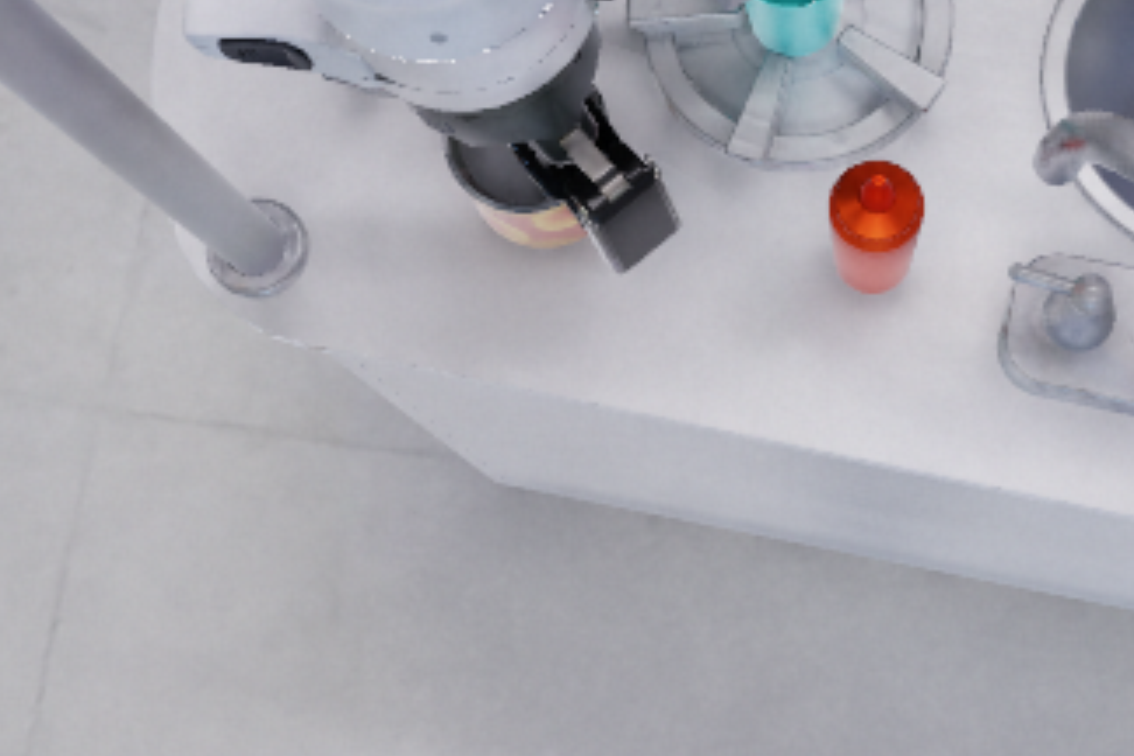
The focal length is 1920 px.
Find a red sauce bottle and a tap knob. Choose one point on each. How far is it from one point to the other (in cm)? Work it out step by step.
Red sauce bottle: pixel (876, 208), depth ≈ 70.3 cm
Tap knob: pixel (1086, 306), depth ≈ 72.2 cm
Difference across the image ≈ 8.7 cm
Depth difference = 72.2 - 70.3 = 1.9 cm
Straight-line distance = sqrt(difference across the image^2 + depth difference^2) = sqrt(8.7^2 + 1.9^2) = 8.9 cm
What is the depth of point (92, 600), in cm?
123.3
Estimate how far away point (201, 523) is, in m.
1.240
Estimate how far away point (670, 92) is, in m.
0.801
